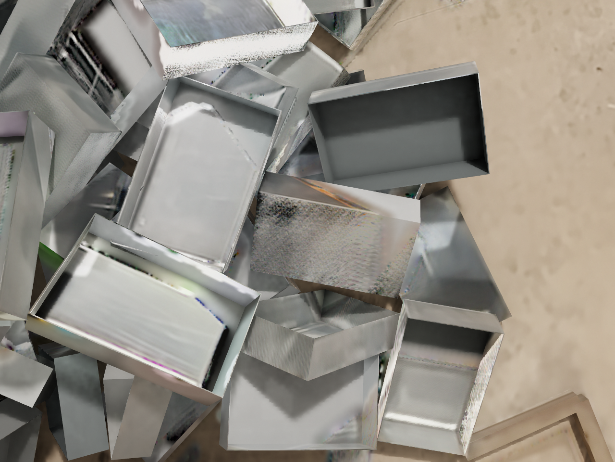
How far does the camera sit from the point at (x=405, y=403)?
approx. 922 millimetres
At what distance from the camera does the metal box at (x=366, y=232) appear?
approx. 786 millimetres
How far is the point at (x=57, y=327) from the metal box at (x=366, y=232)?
approx. 371 millimetres
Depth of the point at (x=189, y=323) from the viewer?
approx. 723 millimetres
